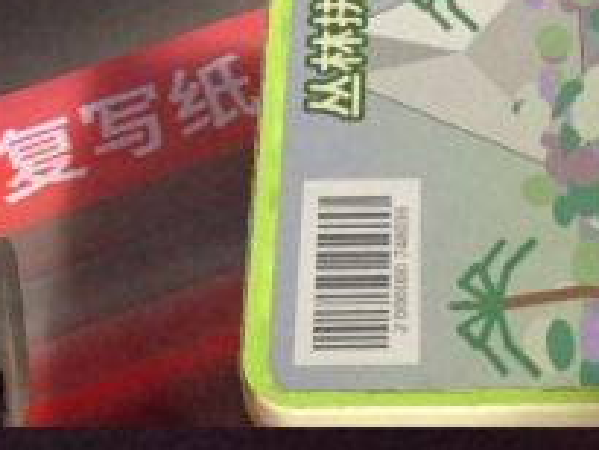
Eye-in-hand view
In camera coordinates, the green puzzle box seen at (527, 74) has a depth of 17.8 cm.
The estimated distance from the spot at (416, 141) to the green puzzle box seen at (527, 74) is 1.7 cm.
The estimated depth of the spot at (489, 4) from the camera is 18.4 cm.
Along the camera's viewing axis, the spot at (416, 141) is 17.5 cm out.
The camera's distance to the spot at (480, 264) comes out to 16.6 cm.
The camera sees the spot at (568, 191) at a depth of 17.0 cm.
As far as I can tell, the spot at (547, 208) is 16.9 cm from the camera.
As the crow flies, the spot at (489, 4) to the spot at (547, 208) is 3.2 cm.
